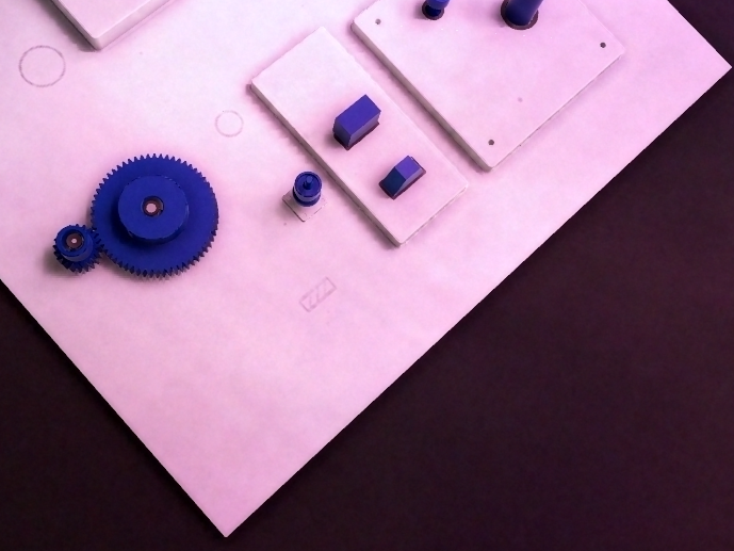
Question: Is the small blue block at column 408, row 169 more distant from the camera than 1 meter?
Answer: No

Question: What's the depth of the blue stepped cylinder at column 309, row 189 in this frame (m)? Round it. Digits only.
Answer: 0.42

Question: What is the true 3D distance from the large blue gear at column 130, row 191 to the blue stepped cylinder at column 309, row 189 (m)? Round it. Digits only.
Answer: 0.09

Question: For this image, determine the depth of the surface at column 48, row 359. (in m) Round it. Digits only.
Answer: 0.42

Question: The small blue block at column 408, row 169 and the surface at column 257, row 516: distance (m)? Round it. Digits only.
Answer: 0.19

